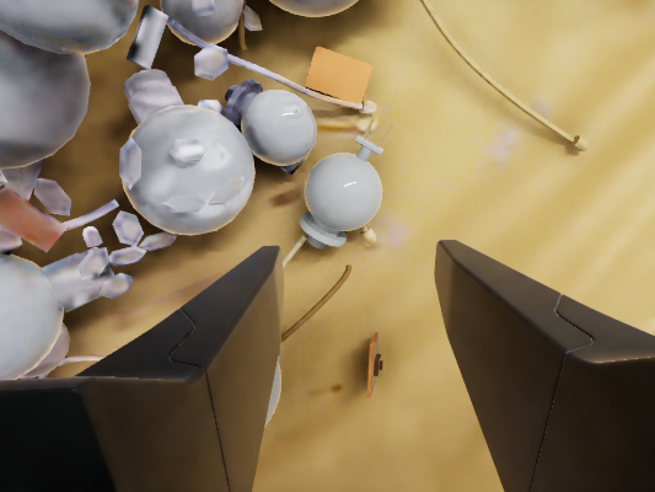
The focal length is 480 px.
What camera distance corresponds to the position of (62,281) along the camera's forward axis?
137 mm

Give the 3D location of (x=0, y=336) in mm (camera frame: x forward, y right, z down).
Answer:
(121, -80, 22)

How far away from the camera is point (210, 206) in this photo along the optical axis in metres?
0.131

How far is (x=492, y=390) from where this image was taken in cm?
8.1

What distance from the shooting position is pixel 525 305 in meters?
0.072

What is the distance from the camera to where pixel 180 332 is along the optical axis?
6.8 centimetres

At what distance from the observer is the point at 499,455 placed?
0.266ft

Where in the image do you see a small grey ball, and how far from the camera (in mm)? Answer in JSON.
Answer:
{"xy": [341, 188], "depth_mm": 138}

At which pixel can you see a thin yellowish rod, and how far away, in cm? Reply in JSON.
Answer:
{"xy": [576, 142], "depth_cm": 15.5}

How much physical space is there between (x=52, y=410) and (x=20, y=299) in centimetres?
10.6

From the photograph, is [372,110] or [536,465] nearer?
[536,465]

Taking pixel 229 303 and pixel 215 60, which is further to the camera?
pixel 215 60

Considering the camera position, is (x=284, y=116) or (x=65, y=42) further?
(x=284, y=116)

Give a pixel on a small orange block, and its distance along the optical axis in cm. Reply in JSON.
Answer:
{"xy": [332, 74], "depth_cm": 15.2}

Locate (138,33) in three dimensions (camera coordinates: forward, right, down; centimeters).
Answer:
(8.2, -3.2, -3.6)

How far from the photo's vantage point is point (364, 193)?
0.457 feet

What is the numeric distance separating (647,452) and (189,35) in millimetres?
125

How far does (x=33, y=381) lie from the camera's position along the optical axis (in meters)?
0.037

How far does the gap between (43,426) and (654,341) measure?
6.8cm
